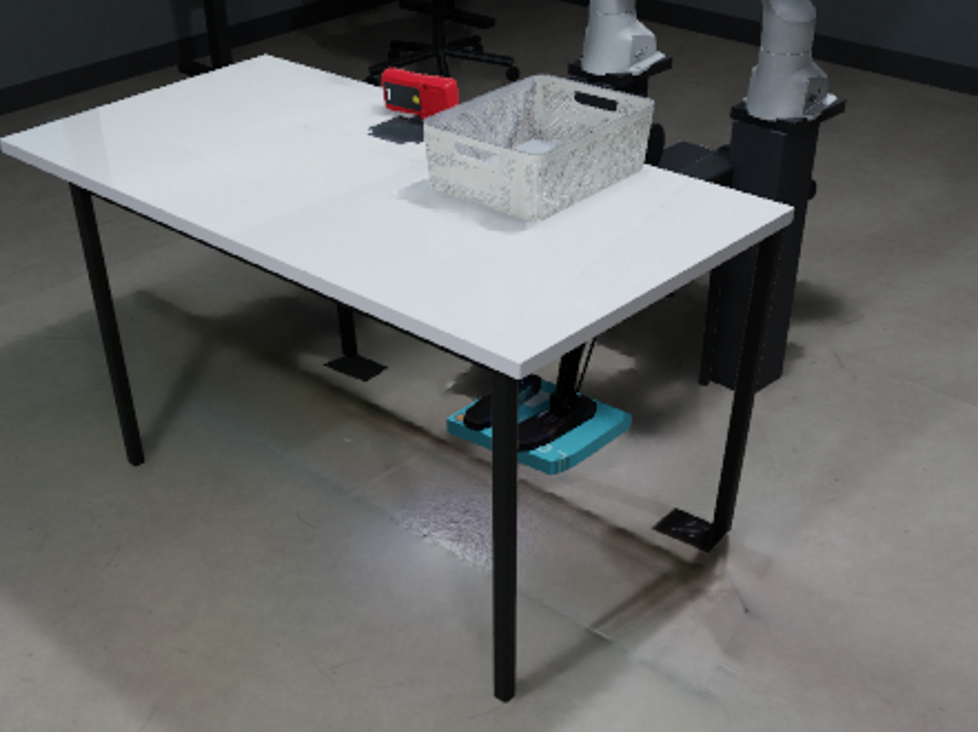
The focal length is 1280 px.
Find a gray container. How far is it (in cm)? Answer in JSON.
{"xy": [513, 169], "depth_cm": 229.9}
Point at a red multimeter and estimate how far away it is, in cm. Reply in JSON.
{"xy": [444, 96], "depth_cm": 272.4}
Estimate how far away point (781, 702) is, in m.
2.398
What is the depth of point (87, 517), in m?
2.964
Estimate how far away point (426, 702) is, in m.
2.437
